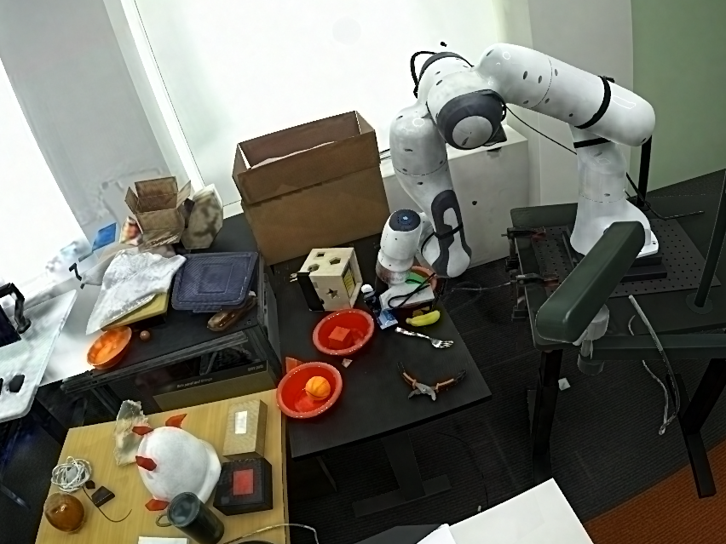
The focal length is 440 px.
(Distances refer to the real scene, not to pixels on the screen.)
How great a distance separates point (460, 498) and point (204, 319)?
3.669 ft

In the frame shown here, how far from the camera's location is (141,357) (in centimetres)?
126.5

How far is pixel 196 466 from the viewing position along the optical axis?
82.9 centimetres

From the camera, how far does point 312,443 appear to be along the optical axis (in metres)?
0.990

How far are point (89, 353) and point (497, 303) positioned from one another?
190.0 centimetres

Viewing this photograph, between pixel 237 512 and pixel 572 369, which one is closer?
pixel 237 512

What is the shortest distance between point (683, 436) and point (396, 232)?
4.846 ft

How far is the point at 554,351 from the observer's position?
1.144 meters

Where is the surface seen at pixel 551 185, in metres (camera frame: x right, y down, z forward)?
(0.977, -0.457, 2.120)

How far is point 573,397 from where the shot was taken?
168.3cm

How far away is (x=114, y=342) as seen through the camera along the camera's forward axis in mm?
1336

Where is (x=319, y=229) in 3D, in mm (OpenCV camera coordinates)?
(-158, -157, 1613)

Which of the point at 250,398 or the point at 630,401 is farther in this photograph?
the point at 630,401

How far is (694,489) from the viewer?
3.872 ft

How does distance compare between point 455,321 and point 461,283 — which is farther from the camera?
point 461,283

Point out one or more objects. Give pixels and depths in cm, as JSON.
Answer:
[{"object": "dark blue plastic lid", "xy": [220, 284], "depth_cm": 136.6}, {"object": "white plush toy", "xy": [167, 476], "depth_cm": 77.7}, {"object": "red bowl", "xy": [353, 320], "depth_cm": 127.1}, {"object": "large cardboard box", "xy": [310, 185], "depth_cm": 149.7}]

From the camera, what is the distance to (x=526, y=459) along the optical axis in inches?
59.97

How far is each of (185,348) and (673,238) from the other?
1.431 metres
